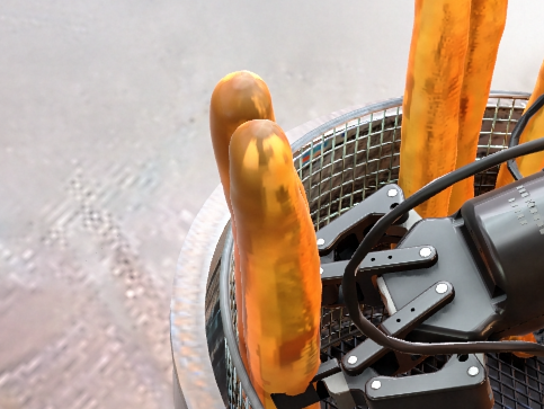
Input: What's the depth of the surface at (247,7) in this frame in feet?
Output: 8.1
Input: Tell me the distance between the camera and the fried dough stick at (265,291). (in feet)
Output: 2.1
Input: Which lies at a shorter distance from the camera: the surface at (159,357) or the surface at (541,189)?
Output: surface at (541,189)
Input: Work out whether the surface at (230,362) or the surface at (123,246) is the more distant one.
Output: surface at (123,246)
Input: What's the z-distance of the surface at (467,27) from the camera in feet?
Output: 2.8
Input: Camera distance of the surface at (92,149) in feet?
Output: 7.0
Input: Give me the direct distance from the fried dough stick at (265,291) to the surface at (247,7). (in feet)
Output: 6.2
